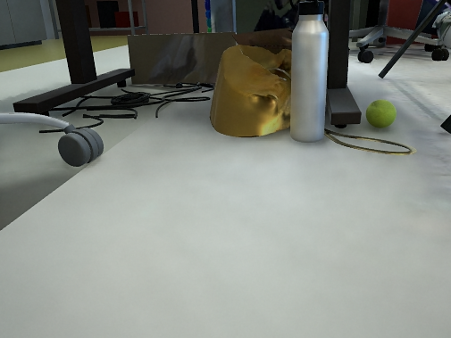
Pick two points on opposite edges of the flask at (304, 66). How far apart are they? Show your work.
Physical span ≈ 7.1 cm
Endpoints: (291, 66), (327, 66)
Span in the image = 327 − 291 = 36 px
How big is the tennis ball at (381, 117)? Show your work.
Physical span ≈ 6.3 cm
Endpoints: (381, 99), (381, 128)
Span in the image = 128 − 99 = 29 px
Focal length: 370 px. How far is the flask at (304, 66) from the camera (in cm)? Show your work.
Distance from the camera = focal length × physical span ÷ span in the image = 370 × 7.1 ÷ 36 = 73.0 cm
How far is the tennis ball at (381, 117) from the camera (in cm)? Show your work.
Distance from the camera = focal length × physical span ÷ span in the image = 370 × 6.3 ÷ 29 = 80.4 cm
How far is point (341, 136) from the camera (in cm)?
79.7
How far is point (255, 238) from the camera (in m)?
0.454
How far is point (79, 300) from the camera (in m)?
0.365
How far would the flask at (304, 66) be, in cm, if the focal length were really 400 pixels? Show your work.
Distance from the camera = focal length × physical span ÷ span in the image = 400 × 7.1 ÷ 36 = 78.9 cm
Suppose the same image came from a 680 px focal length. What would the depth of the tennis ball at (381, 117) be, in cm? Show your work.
Distance from the camera = focal length × physical span ÷ span in the image = 680 × 6.3 ÷ 29 = 147.7 cm
